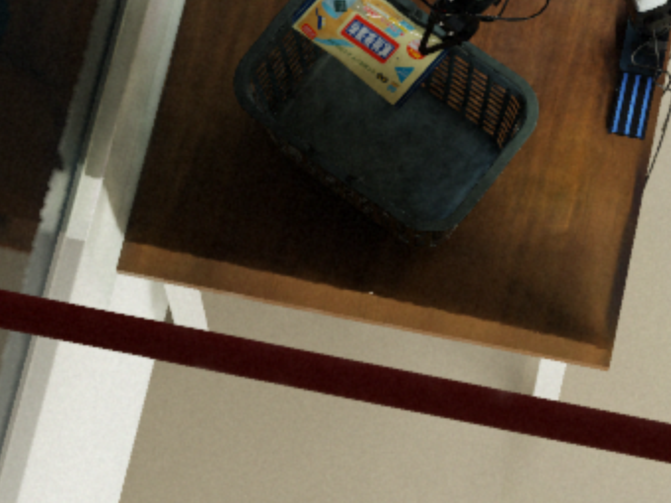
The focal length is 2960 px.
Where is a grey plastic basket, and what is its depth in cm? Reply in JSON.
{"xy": [405, 188], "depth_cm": 483.4}
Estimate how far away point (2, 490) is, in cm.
436.7
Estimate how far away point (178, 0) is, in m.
4.923
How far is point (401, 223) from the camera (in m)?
4.568
